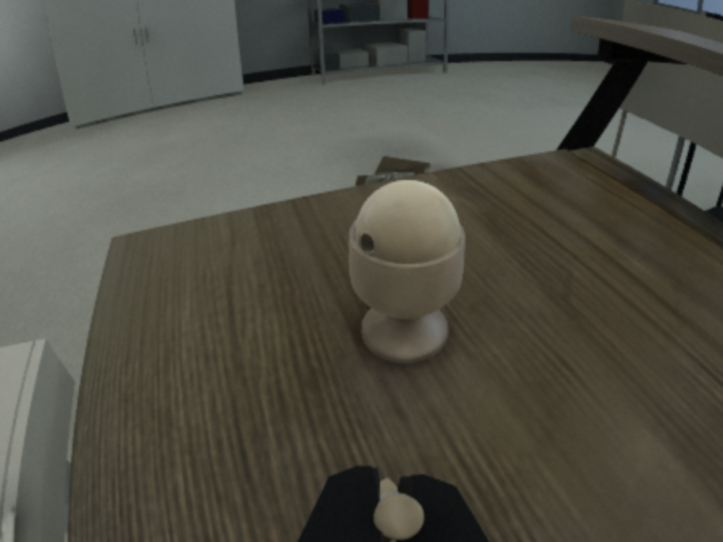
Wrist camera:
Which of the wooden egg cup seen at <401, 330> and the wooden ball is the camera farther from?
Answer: wooden egg cup
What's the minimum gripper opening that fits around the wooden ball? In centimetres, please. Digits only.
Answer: 3.8
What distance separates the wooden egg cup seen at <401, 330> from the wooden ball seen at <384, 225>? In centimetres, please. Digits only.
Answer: 5.8
